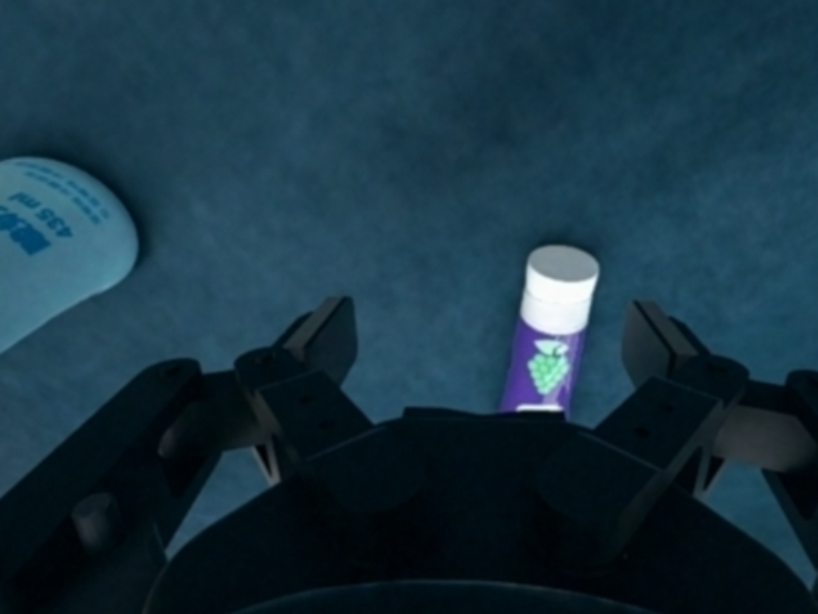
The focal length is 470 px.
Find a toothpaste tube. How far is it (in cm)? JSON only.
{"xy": [539, 349], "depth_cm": 23.2}
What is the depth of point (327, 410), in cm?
7.9
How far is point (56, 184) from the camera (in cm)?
20.2
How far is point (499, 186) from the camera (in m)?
0.220
